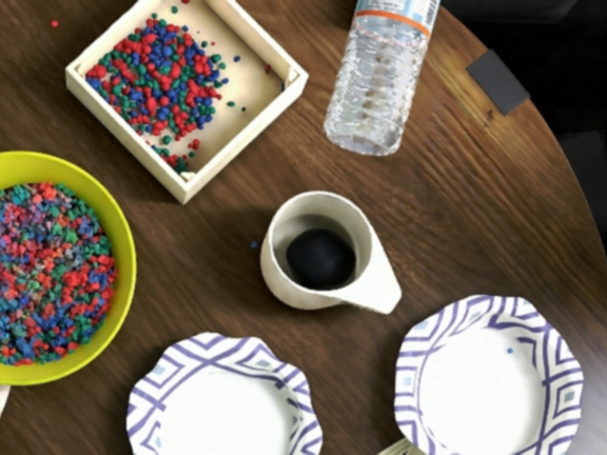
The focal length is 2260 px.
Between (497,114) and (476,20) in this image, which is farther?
(476,20)

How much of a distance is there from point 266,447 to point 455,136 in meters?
0.292

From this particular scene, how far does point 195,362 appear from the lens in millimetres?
1735

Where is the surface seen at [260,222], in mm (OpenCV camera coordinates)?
(-34, -4, 1780)

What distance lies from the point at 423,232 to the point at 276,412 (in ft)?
0.609

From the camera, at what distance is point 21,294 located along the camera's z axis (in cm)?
172.8

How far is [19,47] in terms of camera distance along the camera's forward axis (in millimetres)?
1786

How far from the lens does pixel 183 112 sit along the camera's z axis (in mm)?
1772

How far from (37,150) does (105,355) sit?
171mm

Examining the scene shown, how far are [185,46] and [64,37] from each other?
9.6cm

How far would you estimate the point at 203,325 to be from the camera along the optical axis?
1762 millimetres

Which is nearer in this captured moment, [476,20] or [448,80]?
[448,80]

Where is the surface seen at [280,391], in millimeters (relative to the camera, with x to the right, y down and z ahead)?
(-18, 127, 1752)

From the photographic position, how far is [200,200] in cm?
177.8

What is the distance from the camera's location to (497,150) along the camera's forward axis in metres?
1.807

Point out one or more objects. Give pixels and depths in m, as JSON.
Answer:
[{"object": "wooden box", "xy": [250, 78], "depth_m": 1.791}, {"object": "colored gravel", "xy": [44, 240], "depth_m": 1.737}, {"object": "white patterned bowl", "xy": [465, 354], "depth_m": 1.774}, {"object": "clear water bottle", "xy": [353, 116], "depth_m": 1.737}]

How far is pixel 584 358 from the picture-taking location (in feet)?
5.856
